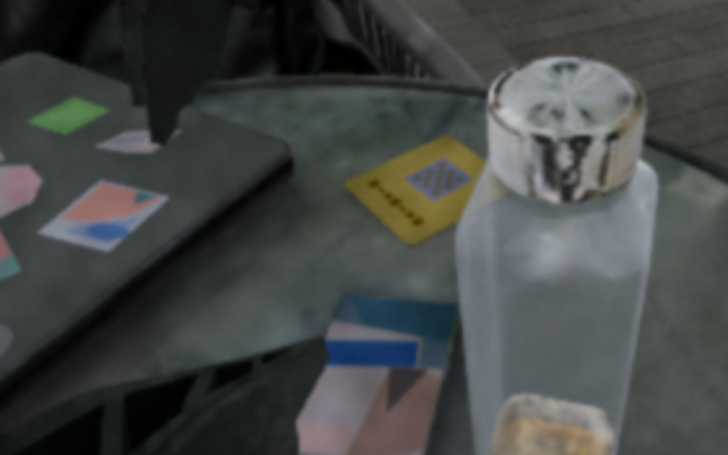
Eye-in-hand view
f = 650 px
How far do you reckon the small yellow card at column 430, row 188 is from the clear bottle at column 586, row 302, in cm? Somewhere around 27.4 centimeters.
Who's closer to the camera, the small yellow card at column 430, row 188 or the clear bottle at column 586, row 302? It looks like the clear bottle is nearer.
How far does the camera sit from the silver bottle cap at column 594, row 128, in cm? About 13.0 centimeters.
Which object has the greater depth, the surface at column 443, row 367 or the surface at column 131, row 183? The surface at column 131, row 183 is the farther one.
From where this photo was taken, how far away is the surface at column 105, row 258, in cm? Maybe 37.9 centimeters.
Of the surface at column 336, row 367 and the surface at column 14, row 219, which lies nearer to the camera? The surface at column 336, row 367, I think.
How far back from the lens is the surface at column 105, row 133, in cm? The surface at column 105, row 133 sits about 46.3 centimeters away.
